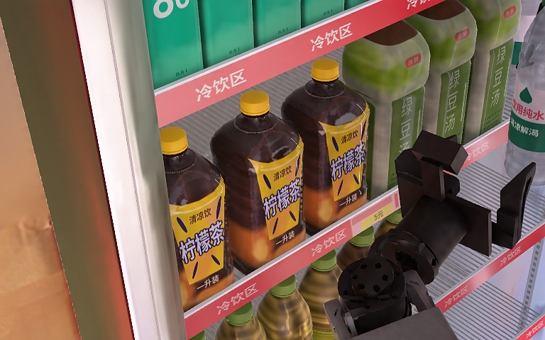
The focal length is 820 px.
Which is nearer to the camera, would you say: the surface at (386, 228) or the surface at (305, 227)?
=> the surface at (305, 227)
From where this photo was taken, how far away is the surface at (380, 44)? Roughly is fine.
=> 87 centimetres
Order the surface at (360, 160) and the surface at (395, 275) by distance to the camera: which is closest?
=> the surface at (395, 275)
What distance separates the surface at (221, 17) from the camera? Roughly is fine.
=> 68 centimetres
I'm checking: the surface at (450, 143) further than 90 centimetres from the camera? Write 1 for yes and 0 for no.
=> 0
